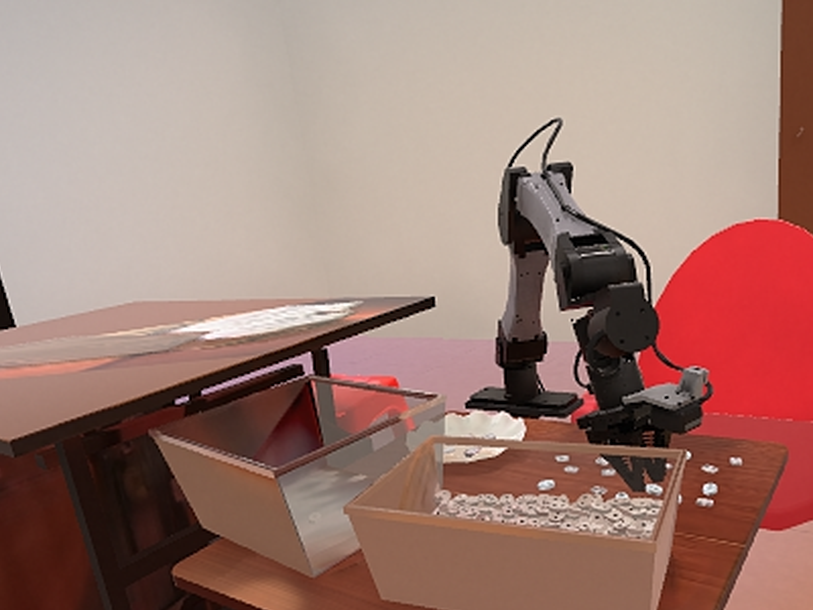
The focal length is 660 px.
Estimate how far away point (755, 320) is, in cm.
141.2
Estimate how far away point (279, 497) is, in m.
0.684
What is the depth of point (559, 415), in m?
1.153
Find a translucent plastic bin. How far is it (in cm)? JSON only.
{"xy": [622, 586], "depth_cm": 54.2}
